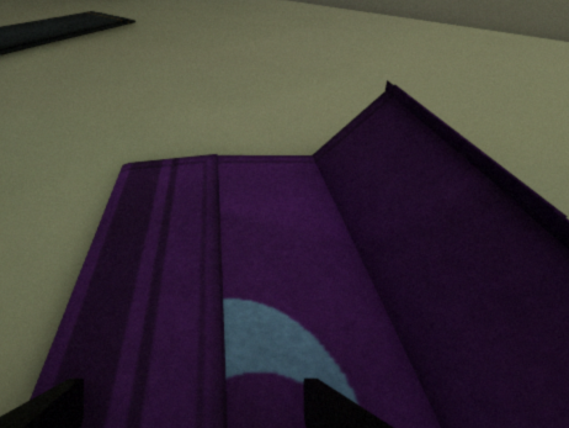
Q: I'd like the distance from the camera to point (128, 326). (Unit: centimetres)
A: around 9.5 cm
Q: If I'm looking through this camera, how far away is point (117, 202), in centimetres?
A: around 12.9 cm
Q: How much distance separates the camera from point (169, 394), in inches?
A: around 3.4 in
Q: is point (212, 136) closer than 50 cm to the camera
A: yes
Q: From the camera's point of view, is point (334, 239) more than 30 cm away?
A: no
